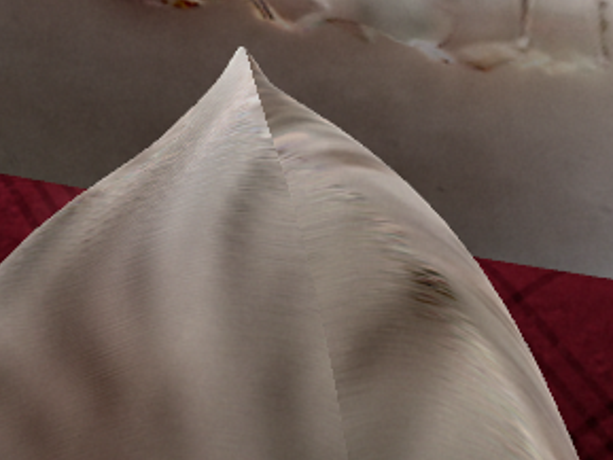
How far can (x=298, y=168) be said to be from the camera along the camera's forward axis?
0.313 feet

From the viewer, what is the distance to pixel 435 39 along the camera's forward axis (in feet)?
1.381

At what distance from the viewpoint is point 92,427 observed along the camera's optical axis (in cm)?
8.1

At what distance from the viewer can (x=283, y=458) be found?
7.7 cm

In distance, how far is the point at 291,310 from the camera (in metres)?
0.084

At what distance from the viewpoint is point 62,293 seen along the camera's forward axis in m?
0.093

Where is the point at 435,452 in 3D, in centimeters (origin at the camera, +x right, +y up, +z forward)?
(1.0, -1.7, 8.1)

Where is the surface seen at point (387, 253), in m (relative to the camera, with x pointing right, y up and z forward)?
(0.007, -0.002, 0.090)

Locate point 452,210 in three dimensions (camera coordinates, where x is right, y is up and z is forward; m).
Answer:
(0.076, 0.010, 0.540)

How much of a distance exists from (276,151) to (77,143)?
54.8 cm

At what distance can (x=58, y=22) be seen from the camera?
1.669 feet

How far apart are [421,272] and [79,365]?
3.0cm

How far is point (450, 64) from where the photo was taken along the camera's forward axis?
1.419 feet

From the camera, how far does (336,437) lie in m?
0.079

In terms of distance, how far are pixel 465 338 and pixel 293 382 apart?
17mm
